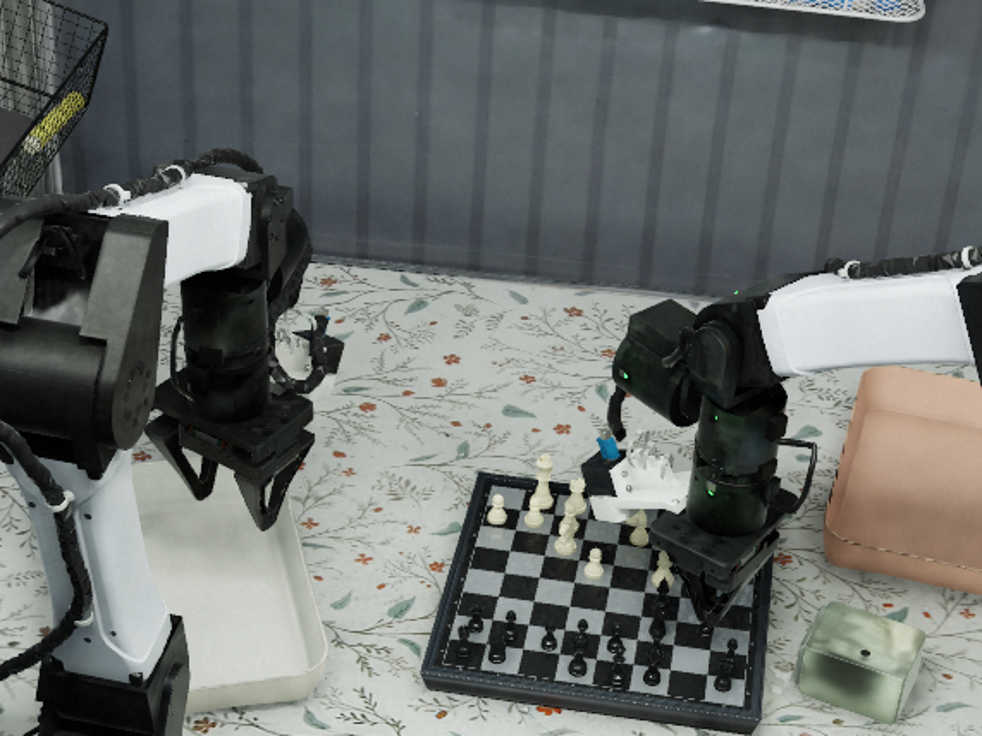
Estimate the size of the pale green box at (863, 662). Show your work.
Physical size ≈ 9.3 cm
Edges: (801, 642), (916, 680)
Apparent size = √((916 − 801)² + (680 − 642)²) = 121 px
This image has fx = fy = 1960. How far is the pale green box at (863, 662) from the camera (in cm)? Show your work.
Distance from the camera = focal length × physical size ÷ apparent size = 1960 × 9.3 ÷ 121 = 150.6 cm
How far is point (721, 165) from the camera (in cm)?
188.8
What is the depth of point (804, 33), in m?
1.80
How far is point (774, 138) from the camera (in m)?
1.87
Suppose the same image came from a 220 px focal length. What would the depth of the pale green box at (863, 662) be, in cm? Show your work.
Distance from the camera = focal length × physical size ÷ apparent size = 220 × 9.3 ÷ 121 = 16.9 cm
